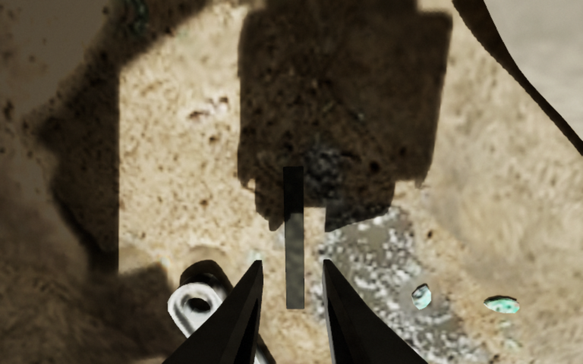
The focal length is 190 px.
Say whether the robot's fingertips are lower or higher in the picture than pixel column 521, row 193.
lower
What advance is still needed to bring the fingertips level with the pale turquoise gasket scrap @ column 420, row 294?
around 0.8 centimetres
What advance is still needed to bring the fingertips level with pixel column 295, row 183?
around 2.7 centimetres
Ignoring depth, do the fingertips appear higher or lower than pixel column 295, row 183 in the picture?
lower
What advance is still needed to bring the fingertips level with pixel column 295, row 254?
around 1.6 centimetres
